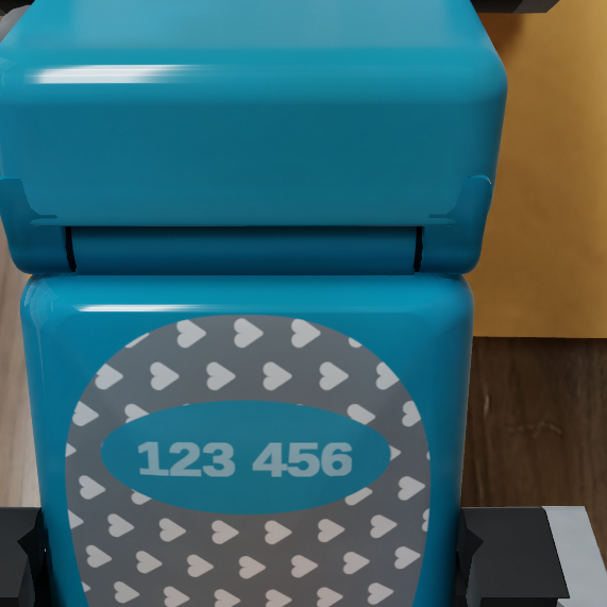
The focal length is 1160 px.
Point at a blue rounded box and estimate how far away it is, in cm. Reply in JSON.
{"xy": [156, 144], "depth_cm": 11.2}
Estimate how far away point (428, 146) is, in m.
0.111
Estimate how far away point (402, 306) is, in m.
0.119
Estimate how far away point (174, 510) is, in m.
0.129
